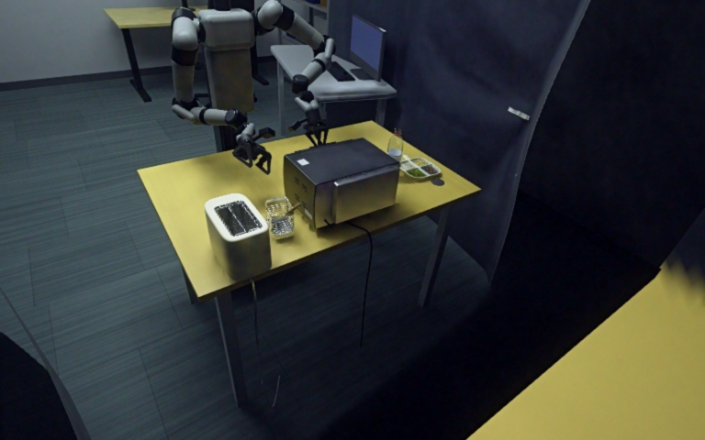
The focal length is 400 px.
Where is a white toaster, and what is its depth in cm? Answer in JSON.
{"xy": [233, 216], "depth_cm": 116.1}
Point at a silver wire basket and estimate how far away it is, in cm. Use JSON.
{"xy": [278, 230], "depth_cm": 128.8}
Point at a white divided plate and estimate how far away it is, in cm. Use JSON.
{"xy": [405, 156], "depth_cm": 181.4}
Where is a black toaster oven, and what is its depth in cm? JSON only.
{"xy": [348, 167], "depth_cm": 134.3}
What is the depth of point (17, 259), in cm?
216.7
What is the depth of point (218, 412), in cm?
159.0
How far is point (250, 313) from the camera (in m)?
1.998
